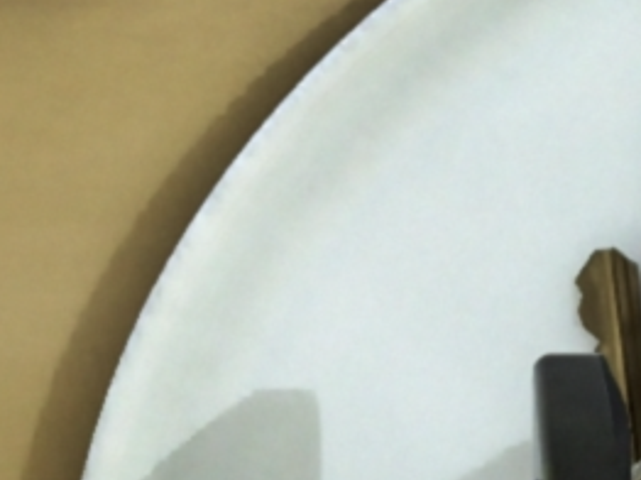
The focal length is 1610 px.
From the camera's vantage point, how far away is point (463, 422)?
220 mm

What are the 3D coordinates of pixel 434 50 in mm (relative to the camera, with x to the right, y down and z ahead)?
(14, -24, 201)

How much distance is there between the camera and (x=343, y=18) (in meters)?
0.21

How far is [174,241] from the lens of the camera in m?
0.23

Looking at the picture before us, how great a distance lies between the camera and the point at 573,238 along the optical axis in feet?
0.69

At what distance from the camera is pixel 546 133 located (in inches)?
8.12

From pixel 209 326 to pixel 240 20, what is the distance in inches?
1.61

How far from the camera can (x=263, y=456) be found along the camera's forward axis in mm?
226

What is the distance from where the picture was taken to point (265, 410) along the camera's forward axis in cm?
22.4

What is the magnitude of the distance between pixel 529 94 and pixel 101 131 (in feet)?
0.19

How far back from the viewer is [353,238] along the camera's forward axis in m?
0.21

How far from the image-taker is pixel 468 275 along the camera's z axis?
21.4cm

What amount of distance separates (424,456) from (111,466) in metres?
0.04

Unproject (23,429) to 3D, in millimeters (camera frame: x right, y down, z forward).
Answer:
(-42, 27, 238)

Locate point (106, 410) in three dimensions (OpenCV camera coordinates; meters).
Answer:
(-0.027, 0.022, 0.213)
